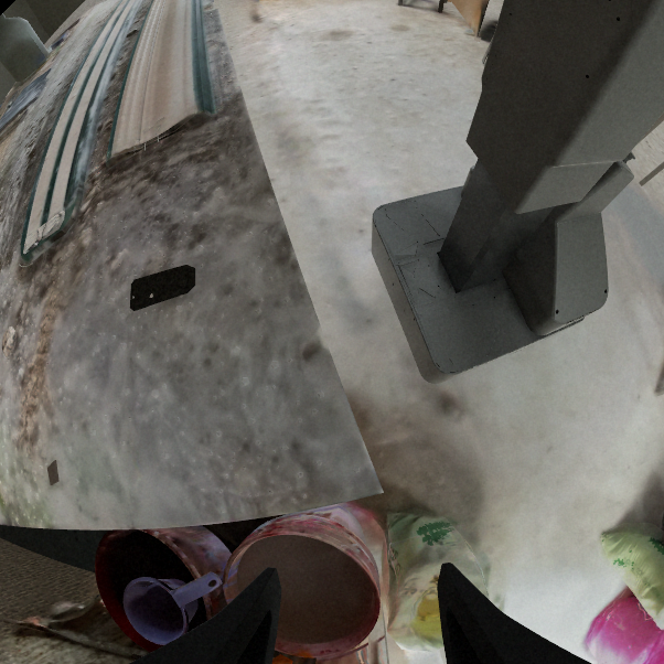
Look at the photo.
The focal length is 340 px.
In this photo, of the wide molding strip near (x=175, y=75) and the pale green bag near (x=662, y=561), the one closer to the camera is the wide molding strip.
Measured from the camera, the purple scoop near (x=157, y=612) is 48 cm away.
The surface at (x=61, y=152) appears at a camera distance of 36 cm.
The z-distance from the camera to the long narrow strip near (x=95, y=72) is 43 cm.
